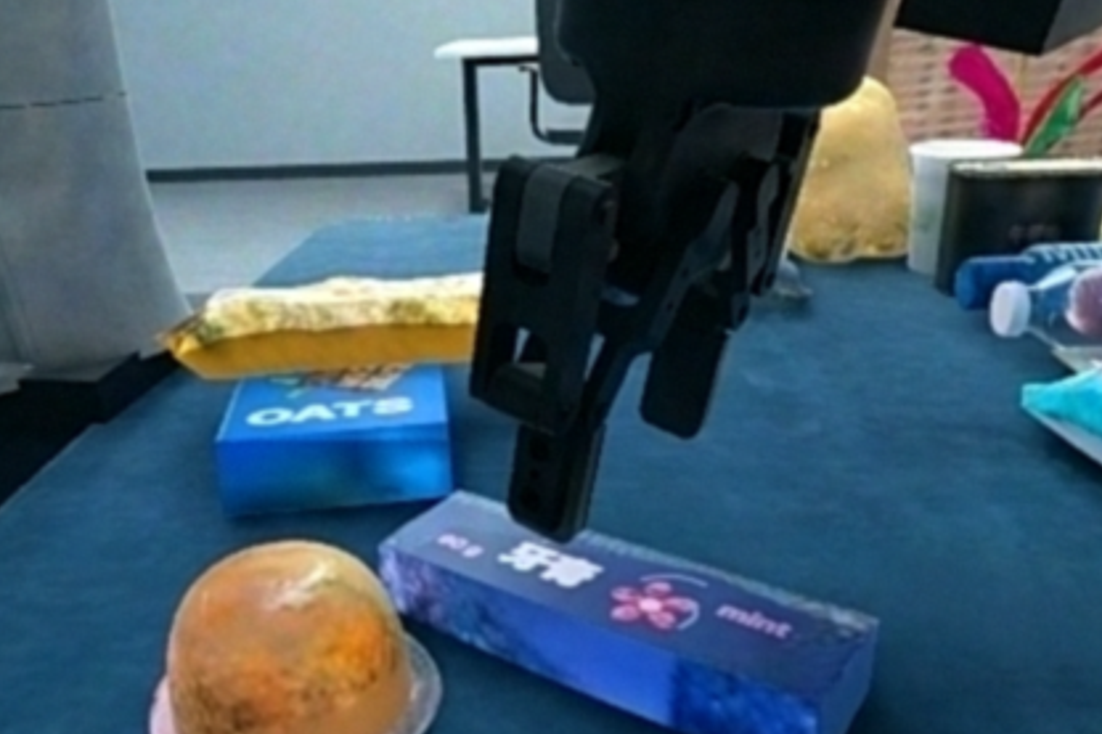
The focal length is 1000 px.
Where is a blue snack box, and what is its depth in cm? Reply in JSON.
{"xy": [287, 433], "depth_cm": 42.6}
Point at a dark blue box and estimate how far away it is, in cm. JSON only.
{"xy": [456, 565], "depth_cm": 33.8}
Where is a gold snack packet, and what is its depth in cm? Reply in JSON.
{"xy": [215, 335], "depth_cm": 47.9}
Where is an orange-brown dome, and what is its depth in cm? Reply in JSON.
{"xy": [252, 666], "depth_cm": 27.8}
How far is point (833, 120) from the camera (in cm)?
77.0
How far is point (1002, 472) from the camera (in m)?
0.444
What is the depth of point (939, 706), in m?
0.305
